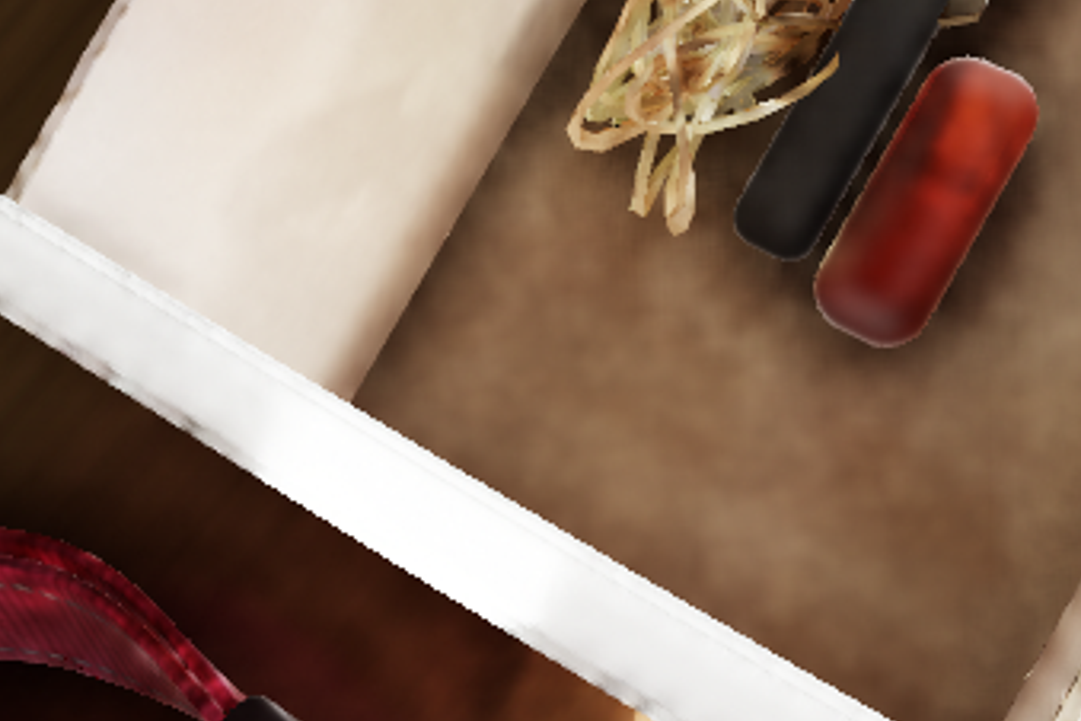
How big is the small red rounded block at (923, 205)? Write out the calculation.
Real size: about 3.0 cm
Endpoints: (850, 334), (1001, 70)
Apparent size = sqrt((1001 - 850)^2 + (334 - 70)^2) = 304 px
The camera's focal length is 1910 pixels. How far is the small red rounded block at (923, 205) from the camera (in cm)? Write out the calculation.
Depth = focal length * real size / apparent size = 1910 * 3.0 / 304 = 18.8 cm
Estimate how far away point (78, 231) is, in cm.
14.9
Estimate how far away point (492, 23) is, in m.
0.198
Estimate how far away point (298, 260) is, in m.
0.185
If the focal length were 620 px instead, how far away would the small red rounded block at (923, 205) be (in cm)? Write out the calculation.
Depth = focal length * real size / apparent size = 620 * 3.0 / 304 = 6.1 cm
